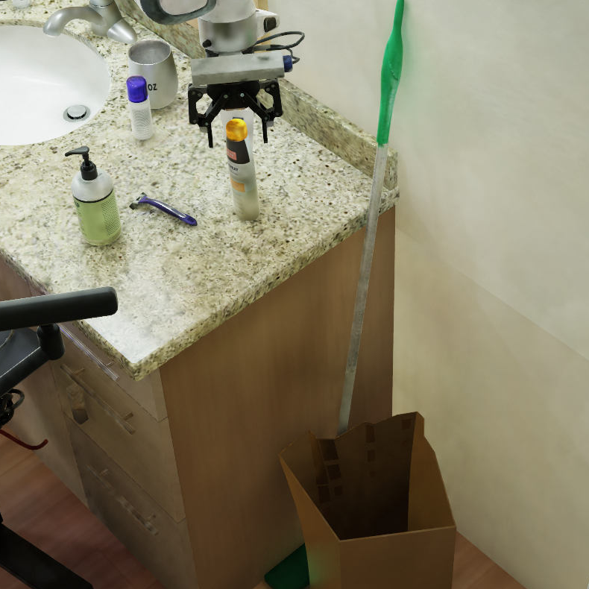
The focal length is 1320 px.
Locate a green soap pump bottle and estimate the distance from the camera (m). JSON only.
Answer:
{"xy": [101, 203], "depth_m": 2.105}

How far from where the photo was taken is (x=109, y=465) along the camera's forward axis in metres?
2.48

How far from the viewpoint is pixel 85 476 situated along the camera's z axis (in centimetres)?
266.2

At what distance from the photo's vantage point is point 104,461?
8.195 ft

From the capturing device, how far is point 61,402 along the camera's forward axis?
2510 millimetres

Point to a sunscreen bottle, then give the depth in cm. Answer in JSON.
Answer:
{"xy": [238, 183], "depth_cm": 213.6}

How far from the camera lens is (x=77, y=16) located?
2.51m

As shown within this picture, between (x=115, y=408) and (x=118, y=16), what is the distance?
796 millimetres

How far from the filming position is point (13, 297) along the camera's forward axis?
239.0 cm

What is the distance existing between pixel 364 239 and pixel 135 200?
0.39 metres

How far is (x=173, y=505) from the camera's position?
2313 mm

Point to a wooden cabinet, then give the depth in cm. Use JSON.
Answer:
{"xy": [137, 531], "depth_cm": 258.0}

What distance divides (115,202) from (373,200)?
16.57 inches

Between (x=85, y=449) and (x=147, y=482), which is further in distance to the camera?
(x=85, y=449)

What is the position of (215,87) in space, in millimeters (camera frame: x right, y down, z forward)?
(-123, -319, 2039)

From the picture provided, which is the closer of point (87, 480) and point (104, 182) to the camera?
point (104, 182)

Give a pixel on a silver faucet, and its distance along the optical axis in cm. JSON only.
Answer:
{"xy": [110, 13], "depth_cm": 255.1}

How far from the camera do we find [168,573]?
2.56 meters

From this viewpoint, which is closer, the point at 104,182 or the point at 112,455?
the point at 104,182

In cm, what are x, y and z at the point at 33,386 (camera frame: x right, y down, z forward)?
(-51.3, 18.1, 260.1)

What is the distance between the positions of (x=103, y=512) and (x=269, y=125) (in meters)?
1.01
